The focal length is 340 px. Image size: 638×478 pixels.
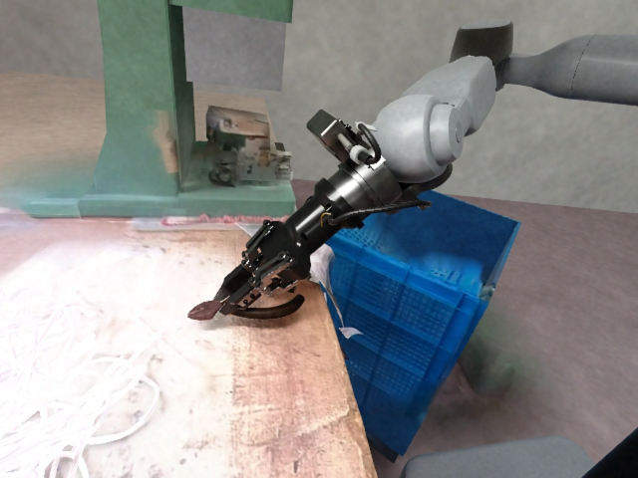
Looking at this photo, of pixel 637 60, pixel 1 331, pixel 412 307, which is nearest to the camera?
pixel 1 331

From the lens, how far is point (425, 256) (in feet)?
4.02

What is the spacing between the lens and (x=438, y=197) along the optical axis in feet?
3.68

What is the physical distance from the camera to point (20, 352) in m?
0.30

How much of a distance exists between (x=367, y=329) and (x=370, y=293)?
112mm

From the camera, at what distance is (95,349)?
296 mm

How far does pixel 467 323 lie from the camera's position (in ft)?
2.33

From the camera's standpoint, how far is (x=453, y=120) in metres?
0.35

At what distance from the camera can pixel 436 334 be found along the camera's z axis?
0.76 meters

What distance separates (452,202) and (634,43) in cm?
66.9

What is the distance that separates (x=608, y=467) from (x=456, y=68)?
2.088 ft

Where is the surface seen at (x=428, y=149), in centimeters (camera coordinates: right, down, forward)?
(11.0, -9.0, 34.6)

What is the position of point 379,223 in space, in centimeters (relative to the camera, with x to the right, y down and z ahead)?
(20.7, -5.3, 118.3)

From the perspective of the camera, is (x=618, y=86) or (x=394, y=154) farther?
(x=618, y=86)

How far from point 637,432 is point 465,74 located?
0.56m

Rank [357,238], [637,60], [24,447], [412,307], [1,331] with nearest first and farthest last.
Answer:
1. [24,447]
2. [1,331]
3. [637,60]
4. [412,307]
5. [357,238]

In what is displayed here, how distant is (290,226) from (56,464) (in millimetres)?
281

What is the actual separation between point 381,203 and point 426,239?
2.896 feet

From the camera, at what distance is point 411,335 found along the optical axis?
80.4 cm

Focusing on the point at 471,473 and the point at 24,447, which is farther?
the point at 471,473

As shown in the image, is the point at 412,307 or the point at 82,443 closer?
the point at 82,443

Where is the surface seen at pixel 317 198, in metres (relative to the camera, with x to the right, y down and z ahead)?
(-0.002, -0.044, 0.376)

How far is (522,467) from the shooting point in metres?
0.83
